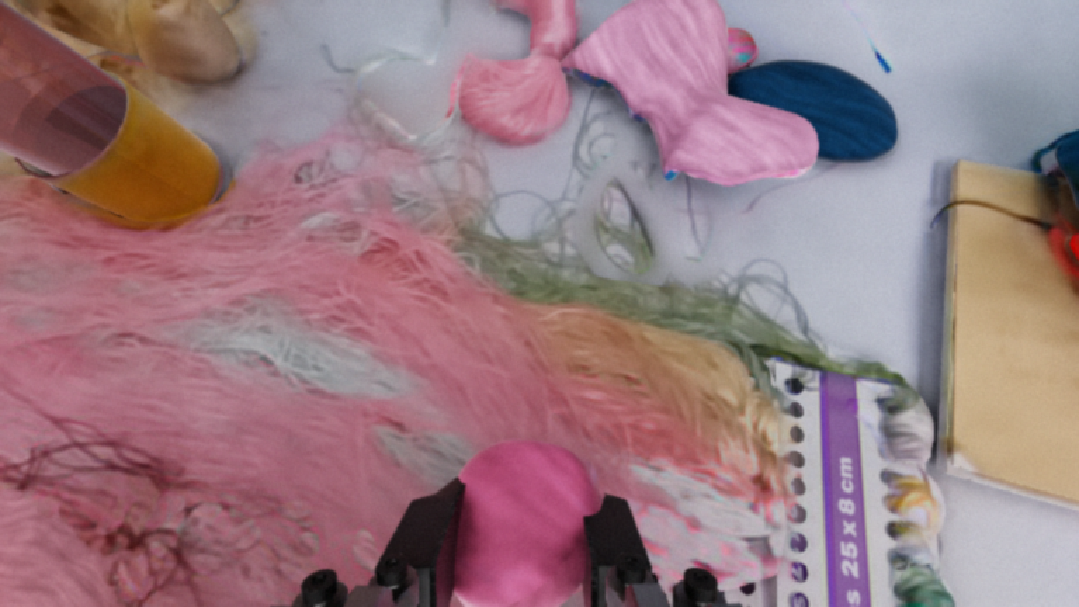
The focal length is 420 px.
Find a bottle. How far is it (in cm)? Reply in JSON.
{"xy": [87, 134], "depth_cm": 23.6}
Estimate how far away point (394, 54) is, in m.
0.35
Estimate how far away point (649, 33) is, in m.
0.30
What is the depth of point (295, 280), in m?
0.27
